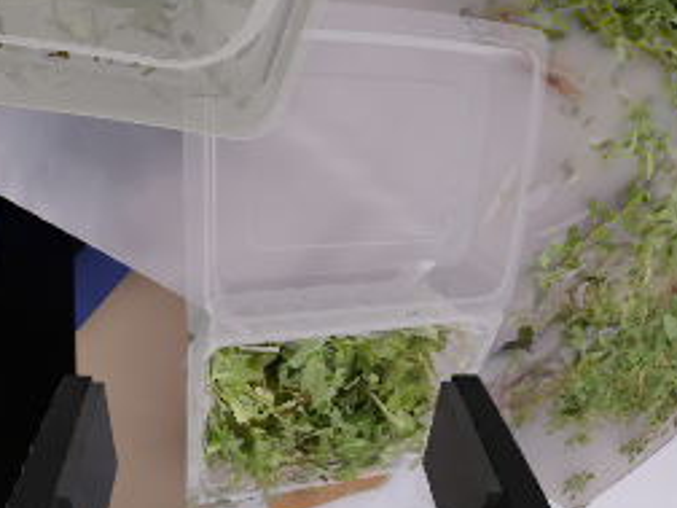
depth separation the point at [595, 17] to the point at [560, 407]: 7.2 inches
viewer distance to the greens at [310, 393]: 9.4 inches
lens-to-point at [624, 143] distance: 10.8 inches
